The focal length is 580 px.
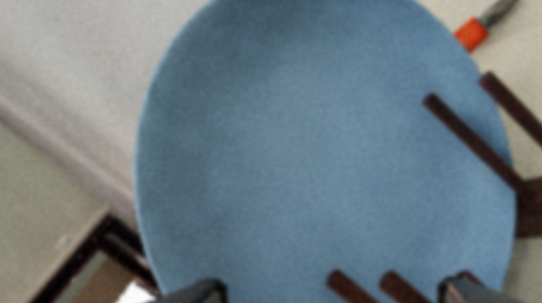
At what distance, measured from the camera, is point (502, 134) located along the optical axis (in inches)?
11.70

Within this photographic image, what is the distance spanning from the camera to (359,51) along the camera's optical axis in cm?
29.5

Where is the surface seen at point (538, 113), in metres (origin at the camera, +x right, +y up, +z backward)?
(0.178, 0.025, -0.366)

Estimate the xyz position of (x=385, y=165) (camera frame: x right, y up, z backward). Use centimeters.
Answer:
(5.8, -0.7, -29.0)

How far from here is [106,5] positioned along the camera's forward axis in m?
1.473

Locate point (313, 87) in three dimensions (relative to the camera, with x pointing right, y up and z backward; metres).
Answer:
(0.021, 0.031, -0.280)

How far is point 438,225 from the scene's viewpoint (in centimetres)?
29.7

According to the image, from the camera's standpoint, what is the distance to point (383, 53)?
11.80 inches

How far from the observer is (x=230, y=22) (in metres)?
0.259

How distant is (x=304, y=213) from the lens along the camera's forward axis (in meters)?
0.267

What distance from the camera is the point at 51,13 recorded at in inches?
68.92

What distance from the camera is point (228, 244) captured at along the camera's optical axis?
25.1 cm
